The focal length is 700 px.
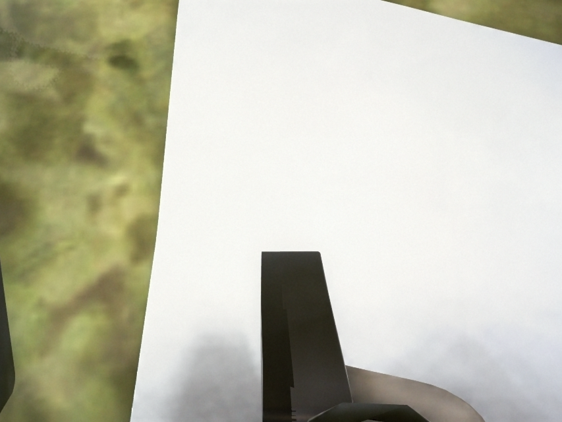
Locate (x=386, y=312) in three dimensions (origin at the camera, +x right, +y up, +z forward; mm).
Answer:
(19, -18, 126)

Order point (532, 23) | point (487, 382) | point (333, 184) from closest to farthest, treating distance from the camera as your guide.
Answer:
1. point (487, 382)
2. point (333, 184)
3. point (532, 23)

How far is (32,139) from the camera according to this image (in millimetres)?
147

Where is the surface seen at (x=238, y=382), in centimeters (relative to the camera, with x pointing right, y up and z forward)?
(-0.7, -2.9, 11.8)

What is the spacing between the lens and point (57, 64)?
0.16 metres

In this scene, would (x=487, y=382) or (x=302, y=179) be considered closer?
(x=487, y=382)

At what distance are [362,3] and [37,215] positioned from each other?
0.294ft

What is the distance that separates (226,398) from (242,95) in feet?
0.22

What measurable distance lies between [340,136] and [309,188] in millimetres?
15

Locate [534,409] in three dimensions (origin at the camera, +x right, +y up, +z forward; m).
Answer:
(0.042, -0.033, 0.117)

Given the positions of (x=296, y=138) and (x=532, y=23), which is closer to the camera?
(x=296, y=138)

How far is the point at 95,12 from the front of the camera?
0.17 m

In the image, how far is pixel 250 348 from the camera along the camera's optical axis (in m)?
0.12

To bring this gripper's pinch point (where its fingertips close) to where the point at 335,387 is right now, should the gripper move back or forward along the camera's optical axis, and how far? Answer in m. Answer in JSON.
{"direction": "back", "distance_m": 0.036}

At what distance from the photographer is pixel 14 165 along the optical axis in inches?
5.64

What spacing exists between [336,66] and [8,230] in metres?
0.08

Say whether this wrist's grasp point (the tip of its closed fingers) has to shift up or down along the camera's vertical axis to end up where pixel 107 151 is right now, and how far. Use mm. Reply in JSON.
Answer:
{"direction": "up", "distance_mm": 27}

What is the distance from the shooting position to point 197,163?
0.14 metres

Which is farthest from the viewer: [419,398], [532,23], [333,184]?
[532,23]

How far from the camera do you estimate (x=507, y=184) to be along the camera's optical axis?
14.1 cm

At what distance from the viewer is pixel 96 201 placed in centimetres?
13.9

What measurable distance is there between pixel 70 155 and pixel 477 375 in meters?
0.09

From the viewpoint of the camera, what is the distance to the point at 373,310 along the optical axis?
12.6 centimetres

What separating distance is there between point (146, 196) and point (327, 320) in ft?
0.25

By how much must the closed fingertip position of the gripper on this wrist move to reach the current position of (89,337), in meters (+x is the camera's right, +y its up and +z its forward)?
(-0.014, -0.008, 0.028)

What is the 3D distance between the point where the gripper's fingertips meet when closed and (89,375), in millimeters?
31
